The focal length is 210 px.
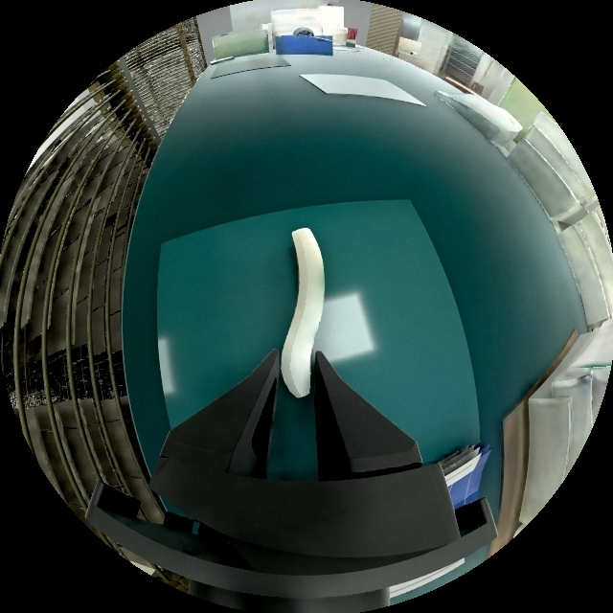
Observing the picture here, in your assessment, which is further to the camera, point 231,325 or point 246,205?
point 246,205

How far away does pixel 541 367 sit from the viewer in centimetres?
12.9

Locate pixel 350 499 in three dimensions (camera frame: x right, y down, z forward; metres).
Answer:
(0.009, 0.040, 0.031)

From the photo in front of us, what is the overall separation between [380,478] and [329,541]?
0.018 metres

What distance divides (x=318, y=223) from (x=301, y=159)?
0.093 metres

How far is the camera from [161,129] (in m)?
0.907

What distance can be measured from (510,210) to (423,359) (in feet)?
0.949

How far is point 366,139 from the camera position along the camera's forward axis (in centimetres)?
20.3

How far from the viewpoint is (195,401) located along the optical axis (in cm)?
11.9

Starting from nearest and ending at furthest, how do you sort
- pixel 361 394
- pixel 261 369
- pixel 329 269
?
1. pixel 261 369
2. pixel 361 394
3. pixel 329 269

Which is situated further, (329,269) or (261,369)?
(329,269)

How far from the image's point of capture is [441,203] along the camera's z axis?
6.93 inches

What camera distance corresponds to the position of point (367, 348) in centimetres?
13.2

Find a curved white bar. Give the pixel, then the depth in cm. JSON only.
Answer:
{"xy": [307, 273], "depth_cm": 12.5}

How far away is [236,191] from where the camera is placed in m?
0.171

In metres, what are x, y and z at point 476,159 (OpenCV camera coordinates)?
(0.287, -0.249, 0.219)

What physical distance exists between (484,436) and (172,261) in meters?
0.301

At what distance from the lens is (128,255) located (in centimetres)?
15.3
